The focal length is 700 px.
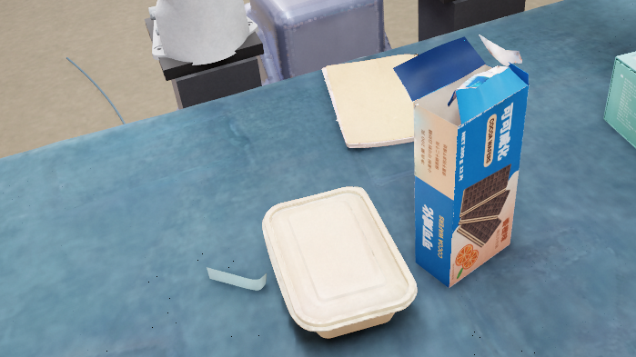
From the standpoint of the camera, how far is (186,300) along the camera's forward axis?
77.1 cm

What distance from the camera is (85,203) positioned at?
2.987ft

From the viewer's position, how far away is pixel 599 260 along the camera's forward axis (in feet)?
2.52

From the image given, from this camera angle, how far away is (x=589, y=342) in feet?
2.27

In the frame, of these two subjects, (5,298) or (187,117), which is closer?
(5,298)

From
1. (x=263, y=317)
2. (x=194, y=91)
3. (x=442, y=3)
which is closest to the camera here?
(x=263, y=317)

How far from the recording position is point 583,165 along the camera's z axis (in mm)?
881

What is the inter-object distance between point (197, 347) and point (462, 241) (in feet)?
0.95

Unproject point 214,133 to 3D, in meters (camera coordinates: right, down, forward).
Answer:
(-0.150, -0.066, 1.004)

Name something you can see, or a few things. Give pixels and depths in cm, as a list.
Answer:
- lidded food container (370, 322): 71.1 cm

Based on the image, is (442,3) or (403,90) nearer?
(403,90)

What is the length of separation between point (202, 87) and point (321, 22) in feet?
0.81

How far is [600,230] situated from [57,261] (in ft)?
2.06

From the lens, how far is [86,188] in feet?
3.07

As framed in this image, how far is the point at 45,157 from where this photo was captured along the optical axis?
1.00m

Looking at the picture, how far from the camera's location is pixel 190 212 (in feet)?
2.89

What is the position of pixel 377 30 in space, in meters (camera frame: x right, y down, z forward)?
(0.107, -0.271, 1.283)

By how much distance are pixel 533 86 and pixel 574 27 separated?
180 mm
